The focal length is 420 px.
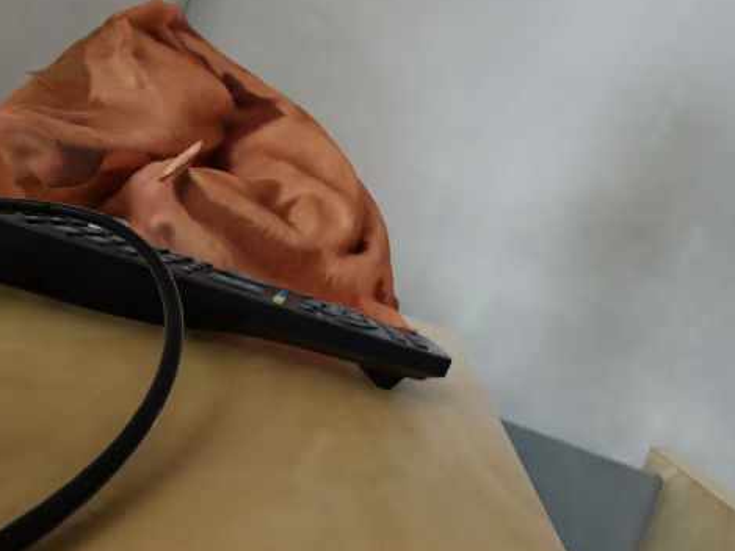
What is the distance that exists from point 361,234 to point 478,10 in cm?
48.5

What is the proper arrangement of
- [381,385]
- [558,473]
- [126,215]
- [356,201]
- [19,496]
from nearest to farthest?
[19,496], [381,385], [126,215], [356,201], [558,473]

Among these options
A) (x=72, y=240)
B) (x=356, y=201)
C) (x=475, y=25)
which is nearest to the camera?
(x=72, y=240)

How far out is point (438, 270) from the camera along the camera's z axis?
1.920ft

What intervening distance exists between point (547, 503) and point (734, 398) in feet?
0.98

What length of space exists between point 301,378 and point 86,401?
0.07 meters

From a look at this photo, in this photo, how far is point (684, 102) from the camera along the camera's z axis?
0.54 m

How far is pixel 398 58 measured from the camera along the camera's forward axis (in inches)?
23.61

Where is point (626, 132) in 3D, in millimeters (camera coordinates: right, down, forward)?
(348, -192, 547)

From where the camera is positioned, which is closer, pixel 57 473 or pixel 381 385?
pixel 57 473

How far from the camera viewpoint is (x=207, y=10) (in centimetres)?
64.9

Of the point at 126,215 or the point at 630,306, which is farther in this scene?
the point at 630,306

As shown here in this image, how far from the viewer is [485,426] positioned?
0.568 ft

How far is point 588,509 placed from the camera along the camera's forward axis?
1.470 feet

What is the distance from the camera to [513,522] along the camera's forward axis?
4.06 inches

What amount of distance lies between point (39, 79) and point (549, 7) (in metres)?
0.60

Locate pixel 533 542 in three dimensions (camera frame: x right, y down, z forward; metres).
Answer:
(0.039, 0.063, 0.097)

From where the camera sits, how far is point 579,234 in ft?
1.82

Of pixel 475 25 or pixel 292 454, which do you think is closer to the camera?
pixel 292 454

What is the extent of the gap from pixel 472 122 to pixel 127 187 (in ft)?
1.60

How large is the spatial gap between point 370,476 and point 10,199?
5.20 inches

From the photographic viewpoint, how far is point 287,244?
229 millimetres

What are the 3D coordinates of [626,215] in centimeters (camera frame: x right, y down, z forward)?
(34.7, -8.1, 54.5)
